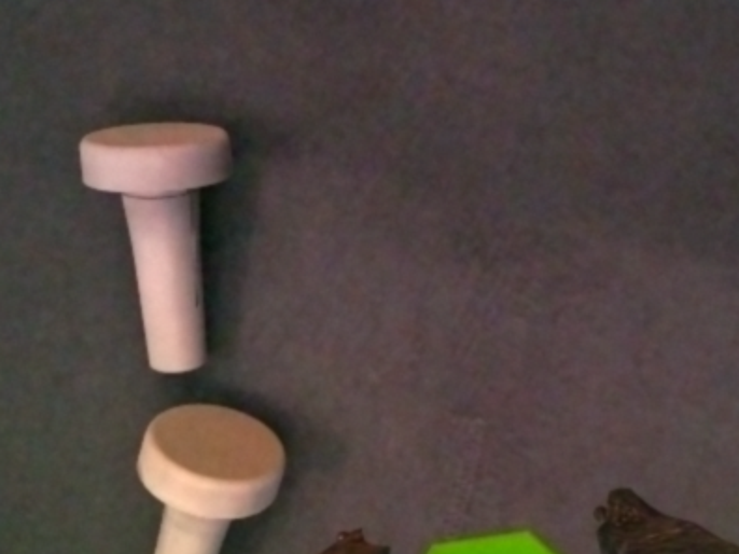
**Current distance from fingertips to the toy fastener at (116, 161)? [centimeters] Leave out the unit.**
12.6

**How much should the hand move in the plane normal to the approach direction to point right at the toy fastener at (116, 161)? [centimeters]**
left 7.2; up 2.7

